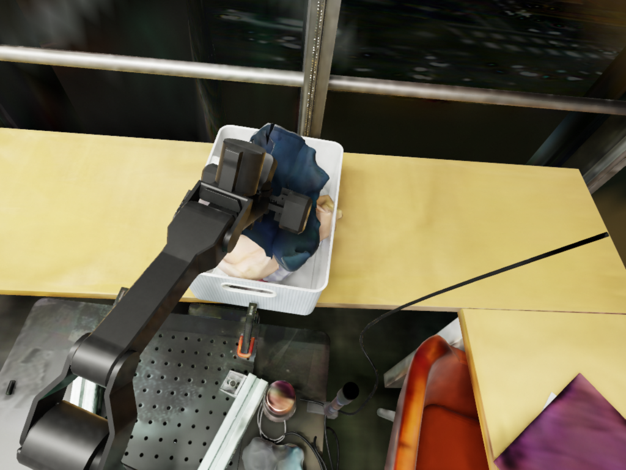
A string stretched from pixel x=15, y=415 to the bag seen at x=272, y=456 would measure 463 millimetres.
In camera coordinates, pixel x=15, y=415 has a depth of 677 millimetres.
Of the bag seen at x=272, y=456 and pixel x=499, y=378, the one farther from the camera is pixel x=499, y=378.
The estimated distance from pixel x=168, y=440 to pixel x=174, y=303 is 397 millimetres.
